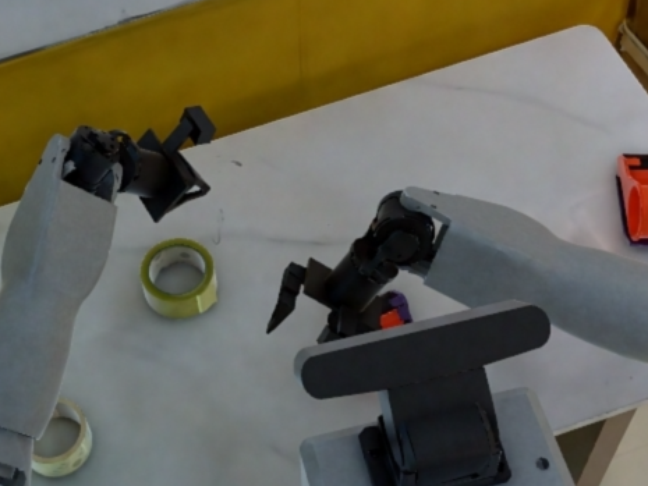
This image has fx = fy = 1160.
Give the depth of the yellow tape roll at column 194, row 251 relative to the camera. Report lengths in feet. Use a full sentence.
From the viewpoint of this photo, the yellow tape roll at column 194, row 251 is 5.3 feet away.
The yellow tape roll at column 194, row 251 width, in feet? Use a full sentence.
Width-wise, the yellow tape roll at column 194, row 251 comes in at 0.3 feet.
Camera distance of the pale green tape roll at column 56, row 469, in feet? Use a full sentence.
As far as I can tell, the pale green tape roll at column 56, row 469 is 4.8 feet from the camera.
